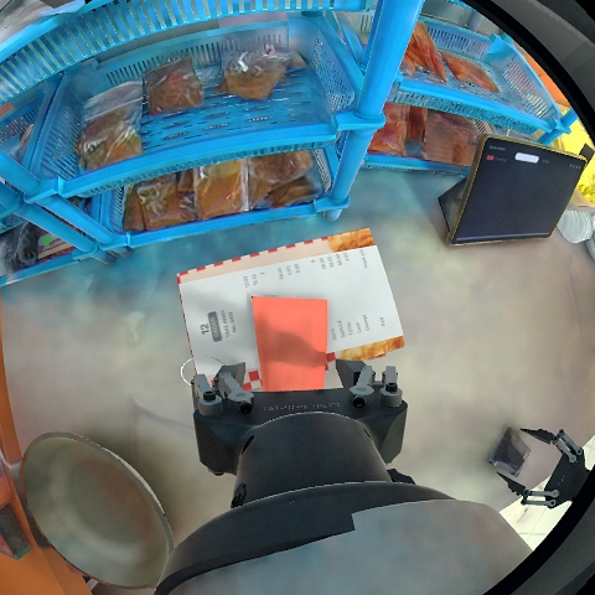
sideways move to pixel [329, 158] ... Right by 0.05 metres.
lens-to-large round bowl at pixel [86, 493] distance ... 0.31 metres.
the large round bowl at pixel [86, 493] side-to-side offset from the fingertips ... Left by 0.29 metres.
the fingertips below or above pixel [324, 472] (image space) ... Above.
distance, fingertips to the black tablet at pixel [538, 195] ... 0.42 metres.
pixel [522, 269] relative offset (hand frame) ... Right by 0.39 metres / up by 0.09 metres / forward by 0.13 metres.
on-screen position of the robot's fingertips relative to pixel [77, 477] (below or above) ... Above.
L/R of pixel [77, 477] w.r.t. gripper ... Left.
